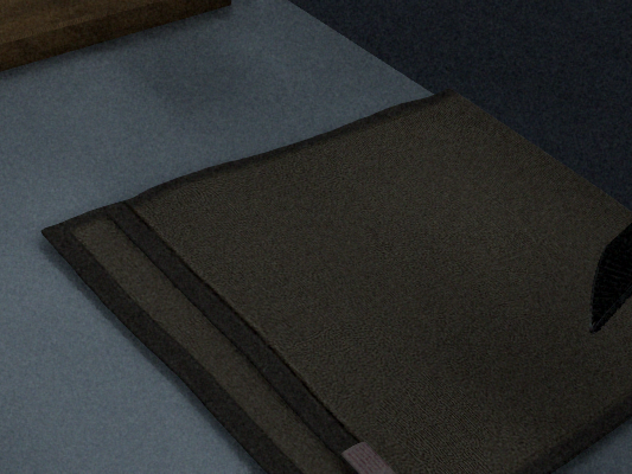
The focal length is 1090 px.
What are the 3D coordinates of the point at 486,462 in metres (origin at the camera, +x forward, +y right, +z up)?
(0.639, 0.100, -0.132)

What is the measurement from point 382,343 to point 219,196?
0.169m

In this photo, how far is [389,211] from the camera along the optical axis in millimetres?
815

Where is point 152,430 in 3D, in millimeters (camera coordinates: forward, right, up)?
(620, -93, -110)

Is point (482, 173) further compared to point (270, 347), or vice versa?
point (482, 173)

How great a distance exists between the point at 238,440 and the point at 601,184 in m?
1.899

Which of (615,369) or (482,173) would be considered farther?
(482,173)

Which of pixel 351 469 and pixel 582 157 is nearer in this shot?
pixel 351 469

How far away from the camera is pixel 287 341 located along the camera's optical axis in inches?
26.96

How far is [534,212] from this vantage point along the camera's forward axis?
849 millimetres

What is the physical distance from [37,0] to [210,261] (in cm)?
35.9

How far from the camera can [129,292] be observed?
69.7cm

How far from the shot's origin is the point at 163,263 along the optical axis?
0.721 metres

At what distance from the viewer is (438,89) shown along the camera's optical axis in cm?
255.9

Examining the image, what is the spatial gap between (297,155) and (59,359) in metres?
0.277

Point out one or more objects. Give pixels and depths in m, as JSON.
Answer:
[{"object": "wooden tray wall", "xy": [52, 32], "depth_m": 0.888}]

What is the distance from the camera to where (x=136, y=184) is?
0.793 meters

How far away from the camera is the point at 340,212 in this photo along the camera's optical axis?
2.632 ft
